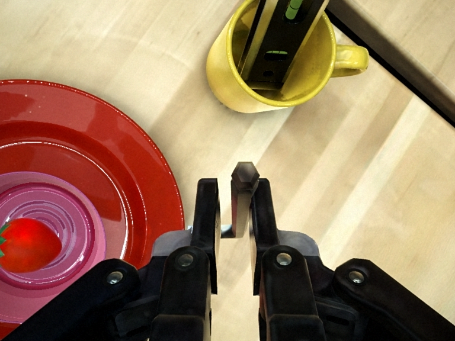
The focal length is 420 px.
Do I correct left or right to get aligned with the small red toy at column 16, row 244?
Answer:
left
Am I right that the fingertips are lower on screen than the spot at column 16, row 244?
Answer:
no
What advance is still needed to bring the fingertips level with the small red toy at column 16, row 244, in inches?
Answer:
4.3 inches
